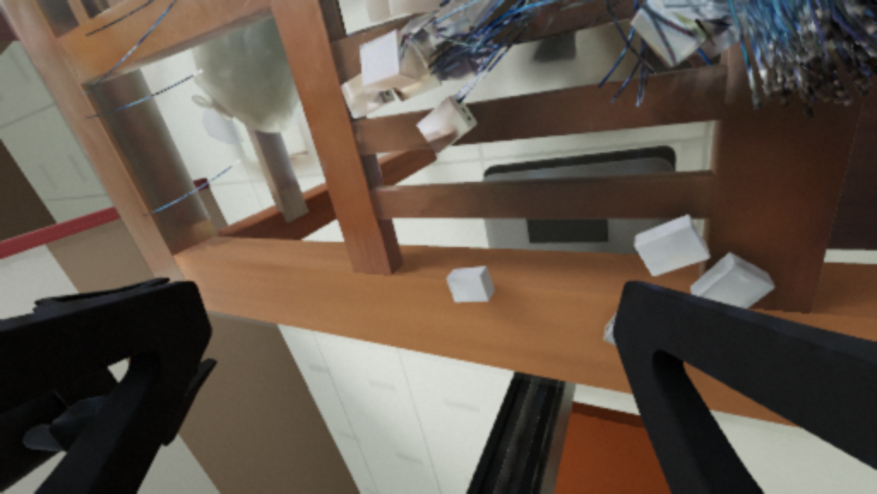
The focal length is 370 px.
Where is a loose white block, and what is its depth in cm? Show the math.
Location: (439, 126)
Opposite edges: (426, 139), (467, 106)
Apparent size = sqrt((467 - 426)^2 + (139 - 106)^2) = 53 px
Physical size: about 3.6 cm
Distance from the camera = focal length * physical size / apparent size = 370 * 3.6 / 53 = 25.1 cm
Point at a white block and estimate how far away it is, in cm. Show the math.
Location: (477, 285)
Opposite edges: (448, 287), (492, 283)
Apparent size = sqrt((492 - 448)^2 + (287 - 283)^2) = 44 px
Physical size: about 3.7 cm
Distance from the camera = focal length * physical size / apparent size = 370 * 3.7 / 44 = 31.1 cm
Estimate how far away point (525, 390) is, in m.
0.701
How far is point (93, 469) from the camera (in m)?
0.057
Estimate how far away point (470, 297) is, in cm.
31.3
